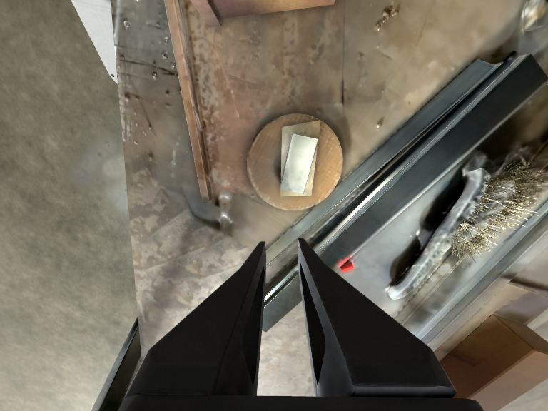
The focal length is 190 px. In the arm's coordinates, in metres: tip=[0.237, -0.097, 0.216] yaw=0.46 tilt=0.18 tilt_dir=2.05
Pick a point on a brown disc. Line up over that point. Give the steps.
Brown disc: at (265, 152)
Where the gripper would land: (280, 179)
Error right in the picture ~ -0.022 m
Error up in the picture ~ 0.042 m
Picture right, in the arm's axes = (cos(yaw), sin(yaw)) = (cos(0.46), sin(0.46)) = (0.896, 0.444)
Picture up, in the arm's axes = (-sin(yaw), cos(yaw)) = (-0.444, 0.896)
Move = error right * picture right + error up * picture up = -0.022 * (0.896, 0.444) + 0.042 * (-0.444, 0.896) = (-0.038, 0.028) m
Target = tip + move = (0.237, -0.097) + (-0.038, 0.028) = (0.199, -0.069) m
Length of the move = sqrt((-0.038)**2 + 0.028**2) = 0.047 m
Lined up before moving (within 0.02 m)? 0.047 >= 0.02, so no
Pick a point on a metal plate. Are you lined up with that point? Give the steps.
Metal plate: at (310, 128)
Where the gripper would land: (280, 179)
Error right in the picture ~ 0.044 m
Error up in the picture ~ 0.072 m
Picture right, in the arm's axes = (cos(yaw), sin(yaw)) = (cos(0.46), sin(0.46)) = (0.896, 0.444)
Picture up, in the arm's axes = (-sin(yaw), cos(yaw)) = (-0.444, 0.896)
Move = error right * picture right + error up * picture up = 0.044 * (0.896, 0.444) + 0.072 * (-0.444, 0.896) = (0.007, 0.084) m
Target = tip + move = (0.237, -0.097) + (0.007, 0.084) = (0.244, -0.013) m
Length of the move = sqrt(0.007**2 + 0.084**2) = 0.084 m
Lined up (within 0.02 m)? 0.084 >= 0.02, so no
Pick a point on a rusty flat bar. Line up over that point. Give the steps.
Rusty flat bar: at (170, 8)
Where the gripper would land: (280, 179)
Error right in the picture ~ -0.122 m
Error up in the picture ~ 0.209 m
Picture right, in the arm's axes = (cos(yaw), sin(yaw)) = (cos(0.46), sin(0.46)) = (0.896, 0.444)
Picture up, in the arm's axes = (-sin(yaw), cos(yaw)) = (-0.444, 0.896)
Move = error right * picture right + error up * picture up = -0.122 * (0.896, 0.444) + 0.209 * (-0.444, 0.896) = (-0.202, 0.133) m
Target = tip + move = (0.237, -0.097) + (-0.202, 0.133) = (0.035, 0.036) m
Length of the move = sqrt((-0.202)**2 + 0.133**2) = 0.242 m
Lined up before moving (within 0.02 m)? 0.242 >= 0.02, so no
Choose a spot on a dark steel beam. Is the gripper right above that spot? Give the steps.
Dark steel beam: at (501, 89)
Where the gripper would land: (280, 179)
Error right in the picture ~ 0.263 m
Error up in the picture ~ 0.103 m
Picture right, in the arm's axes = (cos(yaw), sin(yaw)) = (cos(0.46), sin(0.46)) = (0.896, 0.444)
Picture up, in the arm's axes = (-sin(yaw), cos(yaw)) = (-0.444, 0.896)
Move = error right * picture right + error up * picture up = 0.263 * (0.896, 0.444) + 0.103 * (-0.444, 0.896) = (0.190, 0.209) m
Target = tip + move = (0.237, -0.097) + (0.190, 0.209) = (0.427, 0.112) m
Length of the move = sqrt(0.190**2 + 0.209**2) = 0.282 m
Lined up (within 0.02 m)? 0.282 >= 0.02, so no
